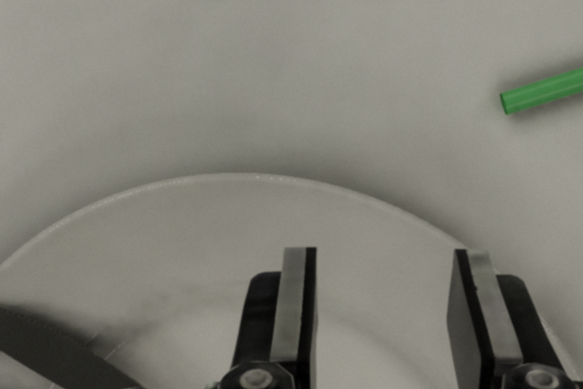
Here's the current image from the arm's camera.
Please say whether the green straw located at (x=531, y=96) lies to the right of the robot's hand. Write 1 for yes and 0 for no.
1
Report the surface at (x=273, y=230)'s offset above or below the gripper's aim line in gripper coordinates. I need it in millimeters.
The up/down move of the end effector in its own frame that lines it up with the surface at (x=273, y=230) is 30 mm down.
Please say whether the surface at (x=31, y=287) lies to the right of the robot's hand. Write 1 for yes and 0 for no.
0
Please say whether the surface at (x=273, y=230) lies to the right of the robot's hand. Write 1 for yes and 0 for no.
0
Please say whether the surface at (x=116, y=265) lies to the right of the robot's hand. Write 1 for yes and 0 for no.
0
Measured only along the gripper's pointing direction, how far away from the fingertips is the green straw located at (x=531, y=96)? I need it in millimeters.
Still 97 mm.
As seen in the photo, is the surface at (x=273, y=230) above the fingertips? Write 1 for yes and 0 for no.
1.
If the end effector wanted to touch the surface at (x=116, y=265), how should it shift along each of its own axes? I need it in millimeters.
It's 87 mm to the left, 44 mm down and 73 mm forward in the gripper's frame.
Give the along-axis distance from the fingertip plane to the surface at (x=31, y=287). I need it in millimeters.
That'd be 70 mm.
